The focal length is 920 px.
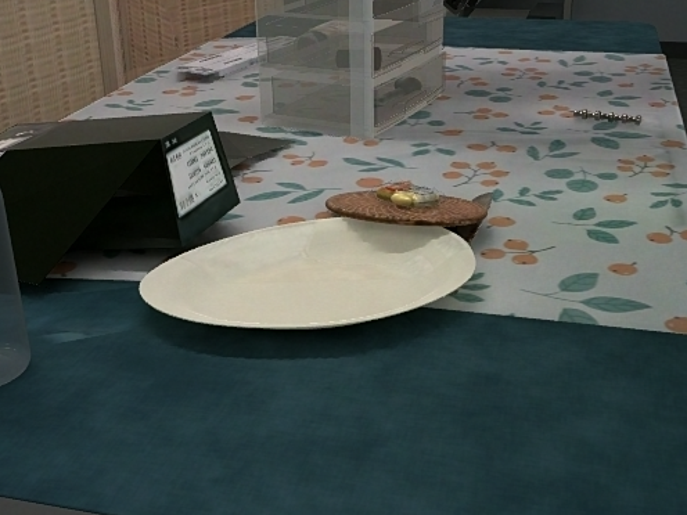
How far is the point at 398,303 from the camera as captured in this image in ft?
2.257

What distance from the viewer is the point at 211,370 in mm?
613

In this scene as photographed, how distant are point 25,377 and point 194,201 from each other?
0.718 ft

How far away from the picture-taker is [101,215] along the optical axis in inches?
32.41

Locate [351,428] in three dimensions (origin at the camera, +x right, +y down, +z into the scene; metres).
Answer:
(0.005, 0.102, 0.551)

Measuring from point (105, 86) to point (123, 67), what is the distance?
542 mm

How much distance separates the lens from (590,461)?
519 mm

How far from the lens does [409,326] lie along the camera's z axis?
26.08 inches

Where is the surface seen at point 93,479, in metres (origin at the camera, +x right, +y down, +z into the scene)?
(-0.139, 0.123, 0.512)

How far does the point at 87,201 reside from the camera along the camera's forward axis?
2.398 feet

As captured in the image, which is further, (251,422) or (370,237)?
(370,237)

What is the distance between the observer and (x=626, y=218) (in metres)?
0.834

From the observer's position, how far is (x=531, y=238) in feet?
2.611

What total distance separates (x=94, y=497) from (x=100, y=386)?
4.39 inches

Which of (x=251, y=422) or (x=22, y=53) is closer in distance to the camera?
(x=251, y=422)

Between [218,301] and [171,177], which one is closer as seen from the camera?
[218,301]

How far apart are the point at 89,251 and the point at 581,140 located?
562 millimetres
